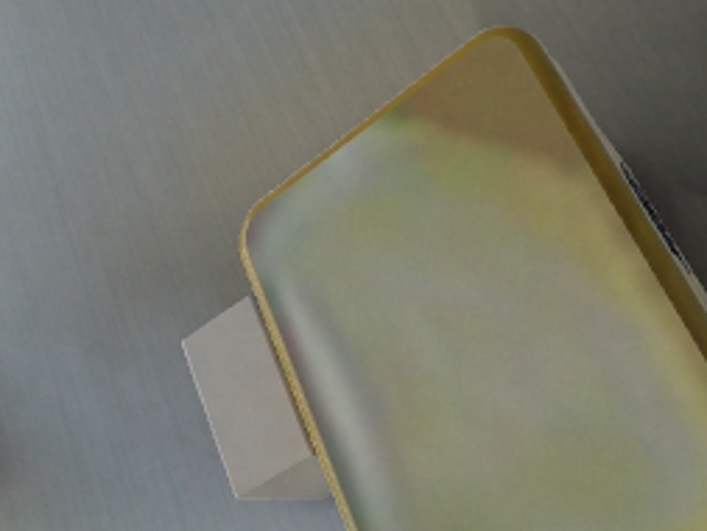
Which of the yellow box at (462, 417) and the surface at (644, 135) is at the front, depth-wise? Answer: yellow box at (462, 417)
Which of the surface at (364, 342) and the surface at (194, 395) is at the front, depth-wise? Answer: surface at (364, 342)
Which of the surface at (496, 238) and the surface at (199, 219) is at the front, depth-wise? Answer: surface at (496, 238)
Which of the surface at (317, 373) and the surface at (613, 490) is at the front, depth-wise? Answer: surface at (613, 490)
